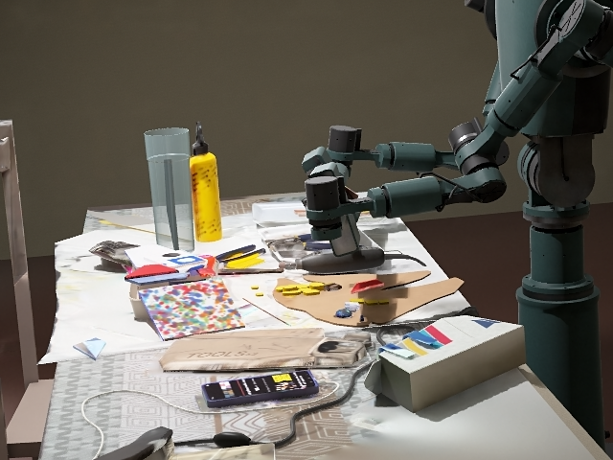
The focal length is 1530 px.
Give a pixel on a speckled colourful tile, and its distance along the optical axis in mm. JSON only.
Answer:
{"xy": [178, 321], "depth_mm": 2554}

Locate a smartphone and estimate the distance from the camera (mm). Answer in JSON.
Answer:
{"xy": [216, 398], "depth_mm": 2198}

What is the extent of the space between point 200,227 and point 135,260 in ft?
1.280

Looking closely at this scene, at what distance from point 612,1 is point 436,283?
0.582m

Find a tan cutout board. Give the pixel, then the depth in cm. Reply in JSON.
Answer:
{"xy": [423, 296], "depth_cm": 266.7}

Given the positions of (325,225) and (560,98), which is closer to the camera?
(325,225)

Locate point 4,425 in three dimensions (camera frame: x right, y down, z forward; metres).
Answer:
(-0.572, 0.371, 2.888)

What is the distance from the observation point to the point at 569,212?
2.826 m

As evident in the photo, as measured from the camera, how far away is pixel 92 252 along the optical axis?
298.5 centimetres

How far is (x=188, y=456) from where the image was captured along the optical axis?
1947 mm

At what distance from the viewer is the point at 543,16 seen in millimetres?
2598

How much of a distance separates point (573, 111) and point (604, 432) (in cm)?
68.1

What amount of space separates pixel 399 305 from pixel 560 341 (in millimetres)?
408

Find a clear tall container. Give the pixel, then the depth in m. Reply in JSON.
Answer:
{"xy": [175, 185], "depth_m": 3.025}

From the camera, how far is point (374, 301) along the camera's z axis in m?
2.641

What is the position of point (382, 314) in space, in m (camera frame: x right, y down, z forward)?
(0.128, 0.143, 2.575)

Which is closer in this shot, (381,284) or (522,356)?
(522,356)

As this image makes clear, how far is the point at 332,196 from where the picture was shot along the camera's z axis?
2.488 metres

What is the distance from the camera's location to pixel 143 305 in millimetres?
2629

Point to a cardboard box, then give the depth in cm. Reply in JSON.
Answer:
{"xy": [465, 348], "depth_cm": 219.4}

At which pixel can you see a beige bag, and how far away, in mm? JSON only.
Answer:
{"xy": [301, 343], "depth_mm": 2400}

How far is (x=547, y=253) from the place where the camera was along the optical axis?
286.2 cm

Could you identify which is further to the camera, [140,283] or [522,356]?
[140,283]
